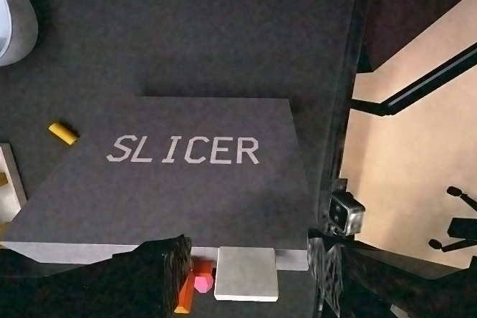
The yellow cylinder at [56, 127] - right of the hand or not?
1: No
2: Yes
1
The surface at [58, 211] - right of the hand or not?
1: Yes
2: No
2
The surface at [144, 179] - right of the hand or not?
1: Yes
2: No
2
Approach-axis distance from fingertips to the yellow cylinder at [56, 127], please.
1: 9.5 cm
2: 20.3 cm
3: 4.4 cm
4: 43.5 cm
2
Identify whether the end effector should move up or down in the wrist image to point at the yellow cylinder at [56, 127].
1: up
2: down
1
The surface at [144, 179]: still ahead of the fingertips after they advance 15 cm in the direction they face?
1: No
2: Yes
1
How far must you still advance to be level with the surface at [58, 211]?
1: 10.1 cm
2: 5.7 cm
2
